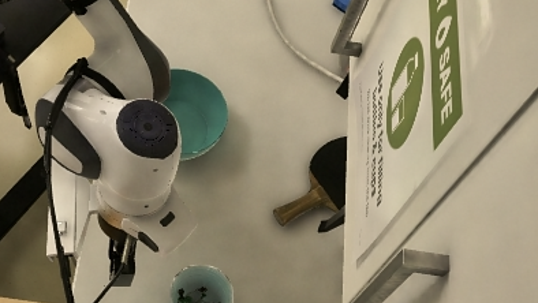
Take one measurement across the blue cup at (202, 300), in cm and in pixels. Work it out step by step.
Real span: about 9.3 cm
Endpoints: (169, 300), (233, 300)
Span in pixels = 233 - 169 = 64 px
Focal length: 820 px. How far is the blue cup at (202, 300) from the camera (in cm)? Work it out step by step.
Distance from the camera = focal length * real span / span in pixels = 820 * 9.3 / 64 = 119.2 cm
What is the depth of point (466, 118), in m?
0.556
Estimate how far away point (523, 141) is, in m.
0.470
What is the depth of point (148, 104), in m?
0.884
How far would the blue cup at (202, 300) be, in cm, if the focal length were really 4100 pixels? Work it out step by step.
Distance from the camera = focal length * real span / span in pixels = 4100 * 9.3 / 64 = 595.8 cm
